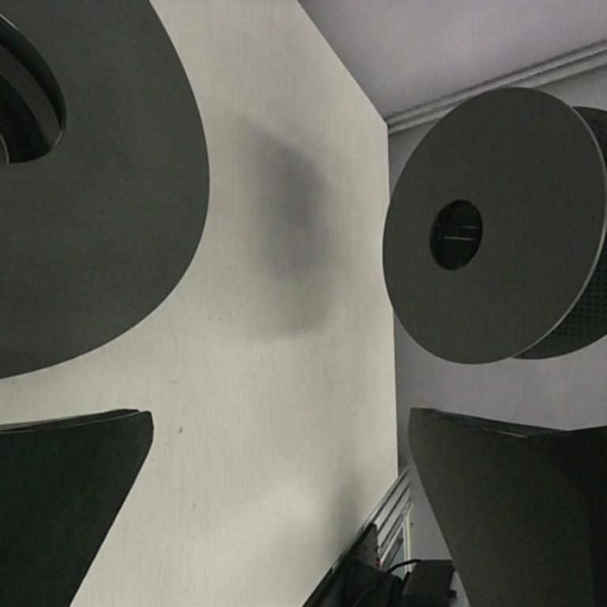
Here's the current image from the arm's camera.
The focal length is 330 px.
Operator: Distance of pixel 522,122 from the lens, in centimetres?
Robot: Roughly 21.0 cm.
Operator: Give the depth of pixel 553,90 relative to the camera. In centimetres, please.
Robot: 59.2 cm from the camera.
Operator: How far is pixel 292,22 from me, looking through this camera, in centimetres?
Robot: About 40.3 cm.
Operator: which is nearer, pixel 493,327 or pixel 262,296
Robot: Closer: pixel 493,327
